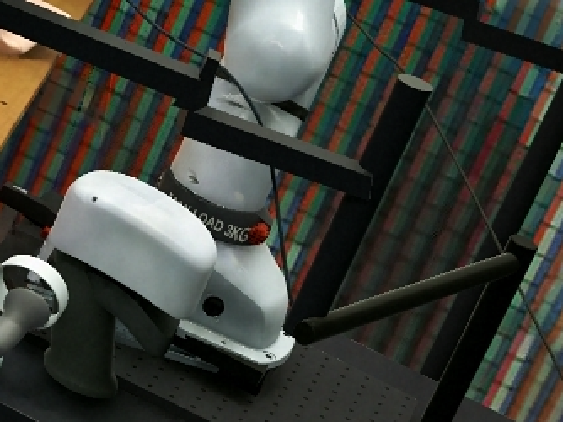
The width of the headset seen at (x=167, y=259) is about 0.6 feet.
